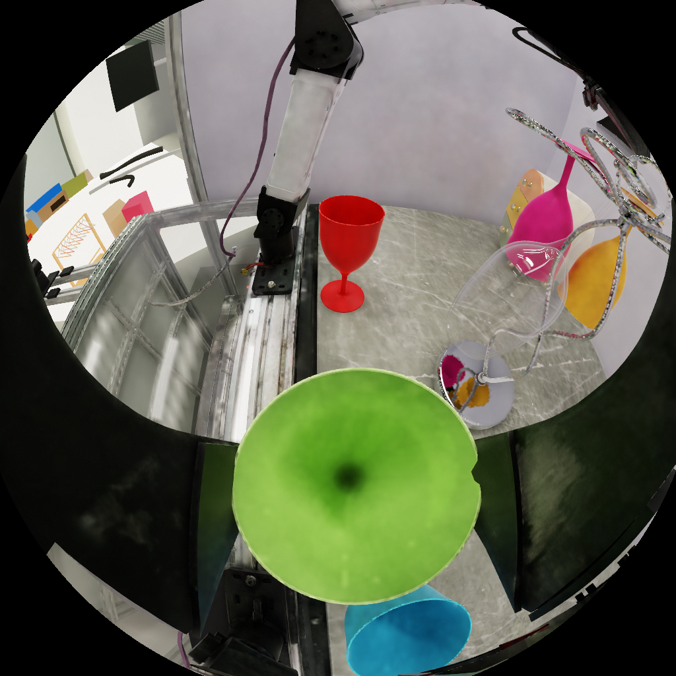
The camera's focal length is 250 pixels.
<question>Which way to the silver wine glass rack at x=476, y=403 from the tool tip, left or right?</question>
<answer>right</answer>
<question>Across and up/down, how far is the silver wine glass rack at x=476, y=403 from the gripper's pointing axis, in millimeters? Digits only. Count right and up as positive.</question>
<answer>190, -106</answer>
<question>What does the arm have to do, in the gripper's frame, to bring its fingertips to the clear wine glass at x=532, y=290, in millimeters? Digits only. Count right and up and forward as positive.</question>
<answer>103, 62, 35</answer>
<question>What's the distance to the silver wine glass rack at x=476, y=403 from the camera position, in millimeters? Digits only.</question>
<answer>309</answer>
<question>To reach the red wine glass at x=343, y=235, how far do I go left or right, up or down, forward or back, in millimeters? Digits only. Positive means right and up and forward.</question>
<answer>0, 108, 220</answer>
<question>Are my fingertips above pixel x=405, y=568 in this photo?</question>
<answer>yes</answer>
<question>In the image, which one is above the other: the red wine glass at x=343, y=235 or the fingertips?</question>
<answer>the red wine glass at x=343, y=235</answer>
